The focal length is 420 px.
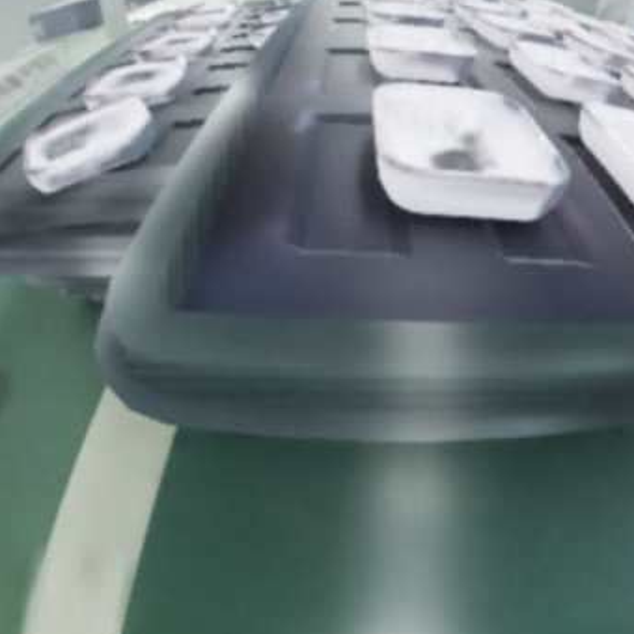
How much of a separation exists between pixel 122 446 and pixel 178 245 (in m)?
0.130

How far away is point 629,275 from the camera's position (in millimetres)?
61

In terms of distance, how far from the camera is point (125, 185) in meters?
0.103

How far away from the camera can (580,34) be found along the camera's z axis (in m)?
0.168

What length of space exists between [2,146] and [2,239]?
58 mm

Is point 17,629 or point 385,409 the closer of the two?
point 385,409

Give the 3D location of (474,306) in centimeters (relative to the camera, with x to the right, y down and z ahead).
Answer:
(2.3, -0.1, 5.8)

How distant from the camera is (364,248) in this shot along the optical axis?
0.224 ft

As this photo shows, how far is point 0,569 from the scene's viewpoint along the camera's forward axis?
0.381ft

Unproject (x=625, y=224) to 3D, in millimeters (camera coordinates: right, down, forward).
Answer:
(66, -18, 72)

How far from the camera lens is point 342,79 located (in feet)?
0.399

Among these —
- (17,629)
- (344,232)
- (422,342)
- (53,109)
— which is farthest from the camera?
(53,109)

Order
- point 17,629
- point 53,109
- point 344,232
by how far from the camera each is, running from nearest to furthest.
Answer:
point 344,232, point 17,629, point 53,109

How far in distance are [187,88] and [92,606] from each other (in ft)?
0.681

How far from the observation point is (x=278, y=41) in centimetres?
13.2

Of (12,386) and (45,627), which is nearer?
(45,627)

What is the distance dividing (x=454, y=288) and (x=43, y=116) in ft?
0.635

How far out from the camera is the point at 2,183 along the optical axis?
113 mm

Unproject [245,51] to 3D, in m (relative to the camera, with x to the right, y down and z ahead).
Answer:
(-0.039, -0.141, 0.190)

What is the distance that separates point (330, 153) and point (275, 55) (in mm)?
64

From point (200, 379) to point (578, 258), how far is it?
0.217ft

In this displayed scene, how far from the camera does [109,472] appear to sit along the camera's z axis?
0.486ft

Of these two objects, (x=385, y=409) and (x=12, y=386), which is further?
(x=12, y=386)
